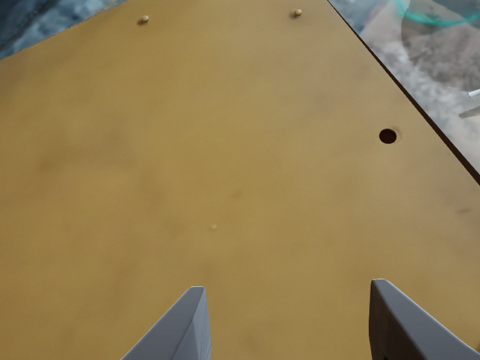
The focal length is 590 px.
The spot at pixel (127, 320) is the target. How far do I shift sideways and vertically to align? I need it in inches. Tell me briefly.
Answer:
2.4 inches left and 3.6 inches down, roughly.
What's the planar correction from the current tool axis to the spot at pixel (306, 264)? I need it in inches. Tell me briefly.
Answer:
It's 0.5 inches right and 3.0 inches down.
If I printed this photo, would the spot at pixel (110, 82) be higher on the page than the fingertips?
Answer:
Yes.
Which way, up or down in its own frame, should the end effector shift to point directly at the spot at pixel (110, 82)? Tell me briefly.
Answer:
Move down.
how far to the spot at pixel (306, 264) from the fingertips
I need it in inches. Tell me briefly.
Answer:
The gap is 5.4 inches.
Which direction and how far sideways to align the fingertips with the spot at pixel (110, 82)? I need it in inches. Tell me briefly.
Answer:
For the spot at pixel (110, 82): 3.2 inches left.
